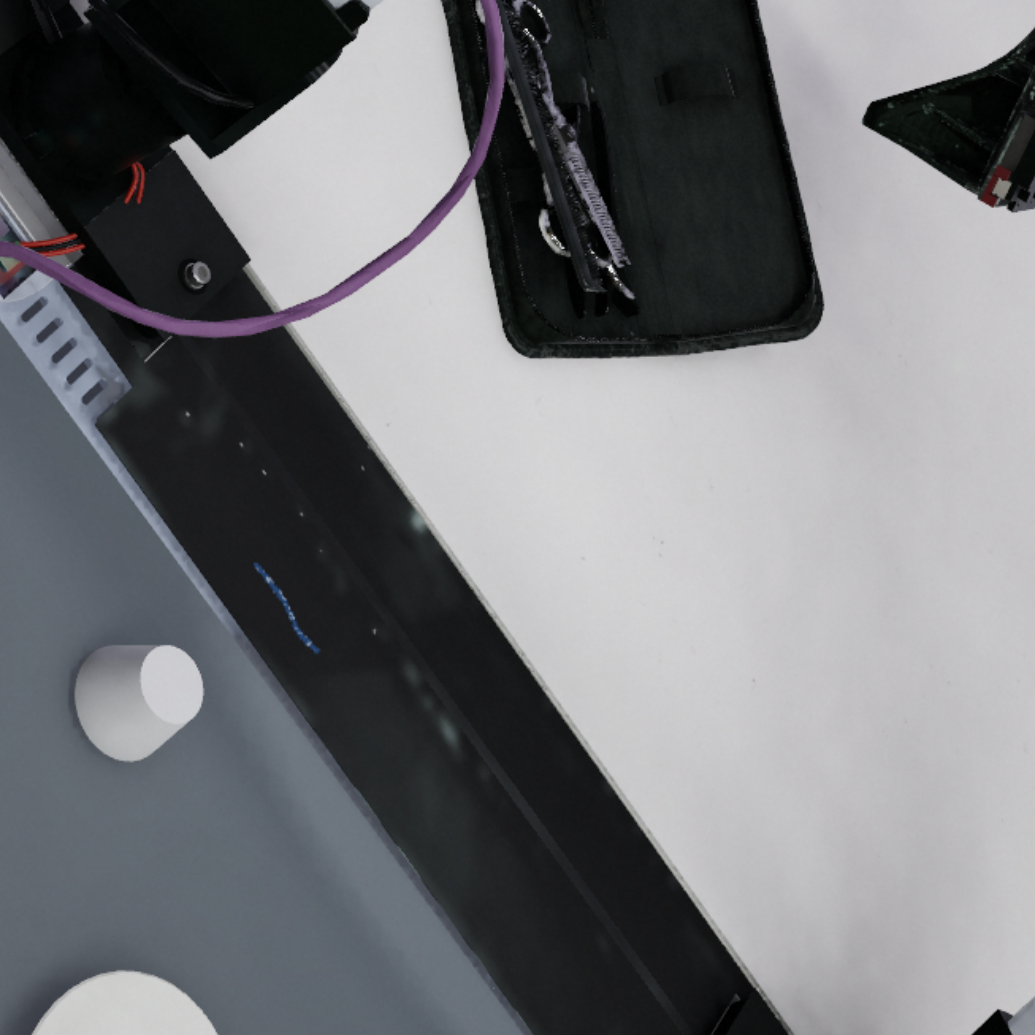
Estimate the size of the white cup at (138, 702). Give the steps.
Physical span ≈ 5.0 cm
Edge pixels: (76, 702), (200, 702)
Span in the image = 200 - 76 = 124 px
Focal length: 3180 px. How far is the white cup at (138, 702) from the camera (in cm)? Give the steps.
Distance from the camera = focal length · physical span / span in the image = 3180 · 5.0 / 124 = 128.2 cm
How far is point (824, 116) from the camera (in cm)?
177.3
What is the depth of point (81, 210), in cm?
136.0
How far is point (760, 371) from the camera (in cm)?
165.6
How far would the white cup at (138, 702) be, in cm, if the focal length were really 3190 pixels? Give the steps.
Distance from the camera = focal length · physical span / span in the image = 3190 · 5.0 / 124 = 128.6 cm
